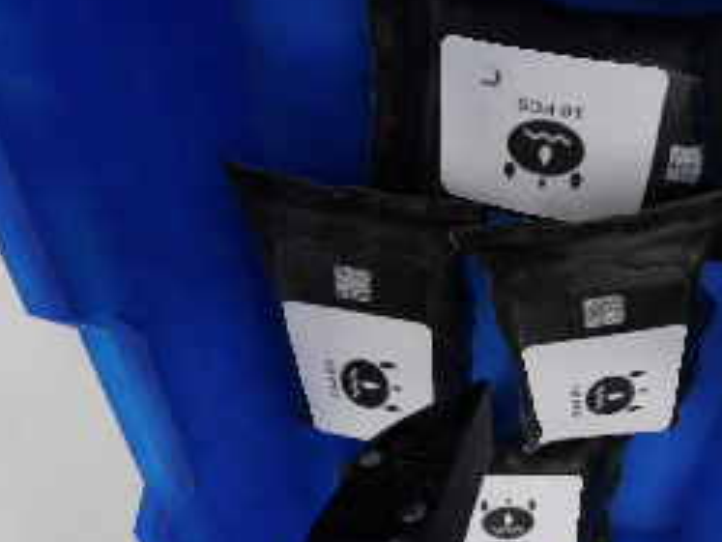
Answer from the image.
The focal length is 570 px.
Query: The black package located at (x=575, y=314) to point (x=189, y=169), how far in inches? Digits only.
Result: 5.0
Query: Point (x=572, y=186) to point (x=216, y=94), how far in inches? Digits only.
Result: 4.5
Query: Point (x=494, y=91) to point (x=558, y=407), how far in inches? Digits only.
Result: 4.3
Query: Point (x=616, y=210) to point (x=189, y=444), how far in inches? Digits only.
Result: 6.6
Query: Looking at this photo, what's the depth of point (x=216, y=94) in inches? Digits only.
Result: 8.2
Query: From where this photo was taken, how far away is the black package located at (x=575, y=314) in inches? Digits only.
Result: 6.5
